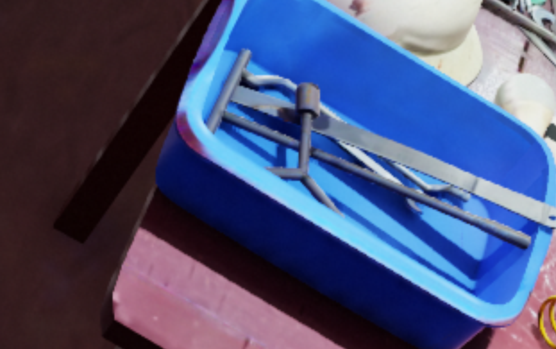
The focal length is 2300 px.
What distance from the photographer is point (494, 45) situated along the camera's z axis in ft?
7.484

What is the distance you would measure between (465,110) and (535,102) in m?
0.117

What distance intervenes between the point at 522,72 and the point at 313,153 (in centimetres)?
36.2

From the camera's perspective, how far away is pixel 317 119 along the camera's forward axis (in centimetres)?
203.4

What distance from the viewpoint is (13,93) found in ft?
11.106

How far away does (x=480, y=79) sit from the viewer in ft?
7.331

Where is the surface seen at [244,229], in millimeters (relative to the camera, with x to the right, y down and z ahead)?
(-28, 46, 1915)

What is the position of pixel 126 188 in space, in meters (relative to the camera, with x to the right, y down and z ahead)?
(-0.222, 0.021, 3.375)

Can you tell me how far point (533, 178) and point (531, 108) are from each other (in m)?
0.116

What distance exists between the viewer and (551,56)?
2311mm

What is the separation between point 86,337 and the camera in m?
3.159

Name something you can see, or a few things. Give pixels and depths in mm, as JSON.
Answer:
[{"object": "flat metal bar", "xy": [347, 131], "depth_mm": 2030}]

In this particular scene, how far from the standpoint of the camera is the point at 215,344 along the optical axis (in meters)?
1.844

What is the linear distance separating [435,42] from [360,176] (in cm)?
22.3

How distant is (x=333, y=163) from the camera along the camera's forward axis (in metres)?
1.993
